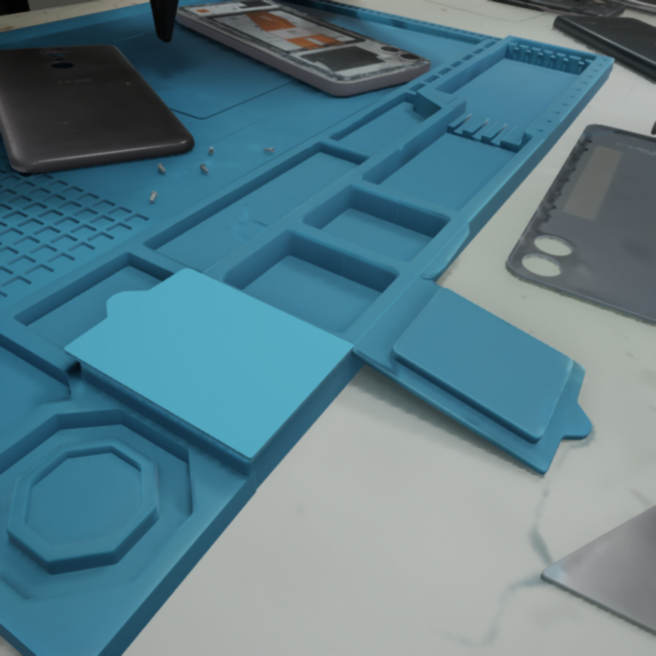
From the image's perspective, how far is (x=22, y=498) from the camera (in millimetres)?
116

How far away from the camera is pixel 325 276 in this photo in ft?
0.617

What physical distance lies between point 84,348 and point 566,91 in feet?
0.948

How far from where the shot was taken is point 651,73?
38.6cm

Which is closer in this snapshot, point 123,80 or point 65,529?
point 65,529

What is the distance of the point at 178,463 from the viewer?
5.12 inches

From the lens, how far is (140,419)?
0.132 meters

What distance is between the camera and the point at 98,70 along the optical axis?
11.81 inches

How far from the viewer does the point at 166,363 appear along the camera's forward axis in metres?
0.136

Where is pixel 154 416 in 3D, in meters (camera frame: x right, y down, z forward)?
(-0.038, 0.019, 0.131)

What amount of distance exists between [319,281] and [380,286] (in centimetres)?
1.9

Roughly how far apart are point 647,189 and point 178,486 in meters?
0.235

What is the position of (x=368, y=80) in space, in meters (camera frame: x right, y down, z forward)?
(0.022, -0.131, 0.317)

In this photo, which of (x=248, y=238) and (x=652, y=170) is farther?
(x=652, y=170)

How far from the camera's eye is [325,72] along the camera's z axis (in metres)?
0.316

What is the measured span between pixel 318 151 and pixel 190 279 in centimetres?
12.1

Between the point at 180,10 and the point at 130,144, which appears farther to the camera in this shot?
the point at 180,10
